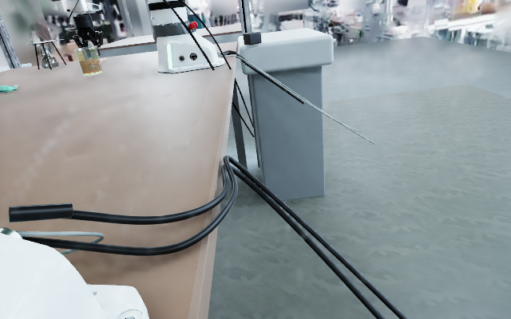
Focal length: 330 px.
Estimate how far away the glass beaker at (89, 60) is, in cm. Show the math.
Real span ≈ 6.9 cm
Edges: (79, 63), (99, 58)
Span in the image = √((99 − 79)² + (63 − 58)²) = 21 px
Depth = focal length × real span ÷ span in the image = 330 × 6.9 ÷ 21 = 108.4 cm
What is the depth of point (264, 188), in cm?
41.2
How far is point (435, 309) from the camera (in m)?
1.057
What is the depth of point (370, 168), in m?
1.926
